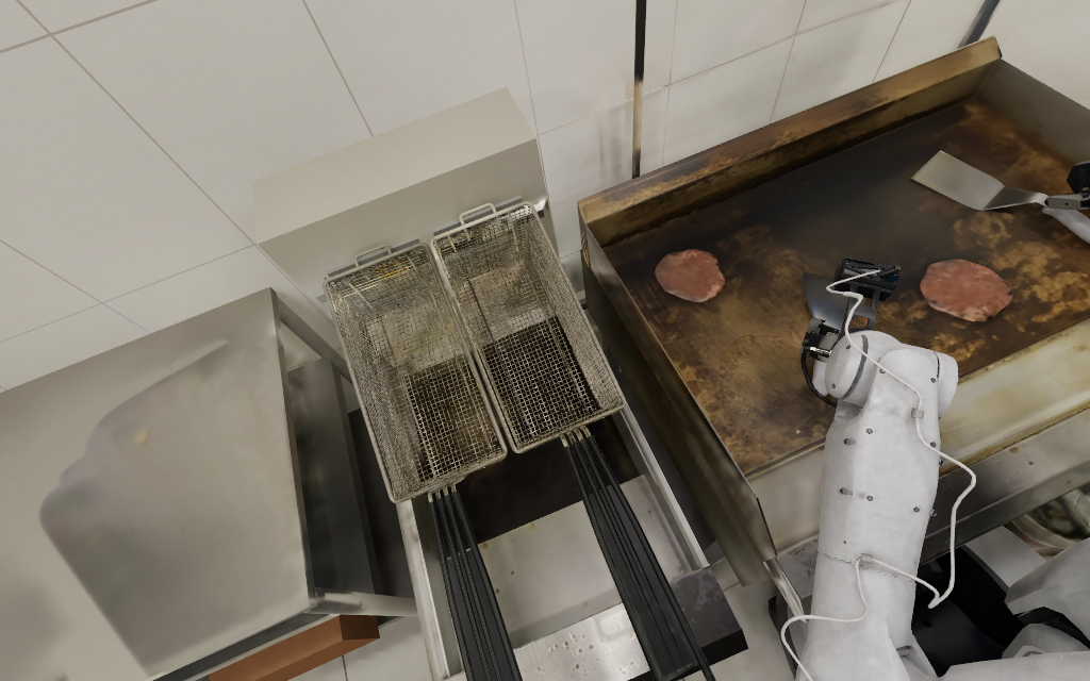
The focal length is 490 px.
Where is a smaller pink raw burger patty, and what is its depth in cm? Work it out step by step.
Location: (696, 275)
Edges: (662, 288), (718, 265)
Span in pixels = √((718 − 662)² + (288 − 265)²) = 61 px
Physical span ≈ 11.7 cm
Distance = focal length × physical span ÷ span in pixels = 490 × 11.7 ÷ 61 = 94.0 cm
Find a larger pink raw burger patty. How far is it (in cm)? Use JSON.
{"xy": [981, 289], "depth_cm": 82.7}
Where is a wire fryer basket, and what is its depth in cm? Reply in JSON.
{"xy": [681, 652], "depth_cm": 46.3}
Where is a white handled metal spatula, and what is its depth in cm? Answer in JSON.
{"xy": [955, 186], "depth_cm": 94.6}
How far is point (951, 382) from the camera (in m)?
0.478
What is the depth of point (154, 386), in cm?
100.0
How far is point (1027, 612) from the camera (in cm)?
72.1
